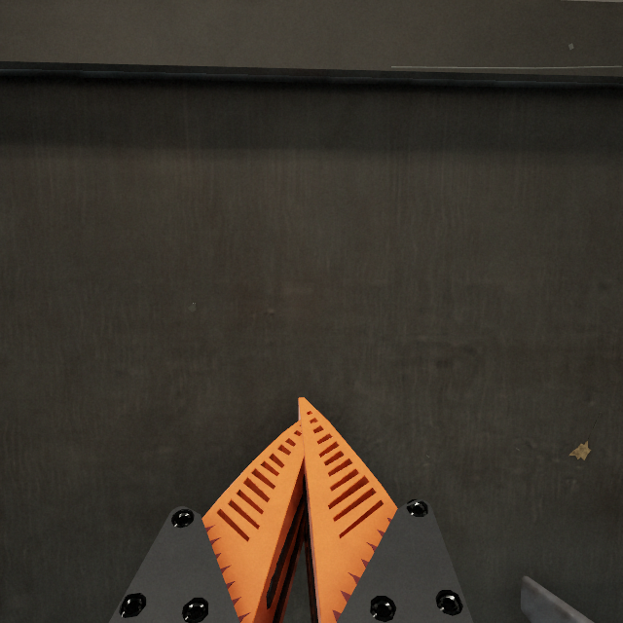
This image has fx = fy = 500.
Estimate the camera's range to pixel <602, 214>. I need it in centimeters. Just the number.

14.8

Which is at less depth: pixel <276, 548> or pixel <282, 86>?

pixel <276, 548>

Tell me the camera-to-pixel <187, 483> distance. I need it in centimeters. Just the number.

15.3

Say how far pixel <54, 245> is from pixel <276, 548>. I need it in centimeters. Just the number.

10.1

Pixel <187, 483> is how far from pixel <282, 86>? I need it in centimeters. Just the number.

11.8

